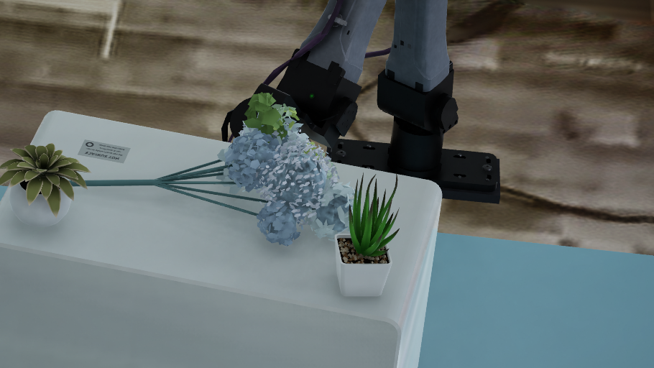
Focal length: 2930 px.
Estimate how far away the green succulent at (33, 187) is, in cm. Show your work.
Physical size ≈ 7.5 cm
Edge pixels: (13, 211), (61, 154)
Apparent size = √((61 - 13)² + (211 - 154)²) = 75 px
Distance from the camera = focal length × physical size / apparent size = 2930 × 7.5 / 75 = 293.0 cm
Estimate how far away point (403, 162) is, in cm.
349.1
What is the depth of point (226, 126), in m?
3.180
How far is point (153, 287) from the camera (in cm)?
287.1
